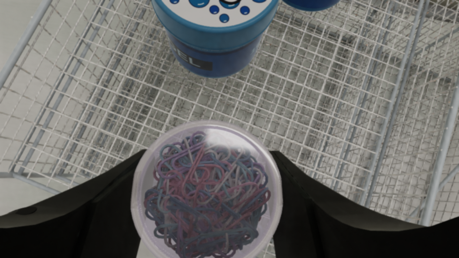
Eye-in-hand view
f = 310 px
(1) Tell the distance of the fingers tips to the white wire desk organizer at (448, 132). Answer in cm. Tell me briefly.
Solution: The white wire desk organizer at (448, 132) is located 12.3 centimetres from the end effector's fingertips.
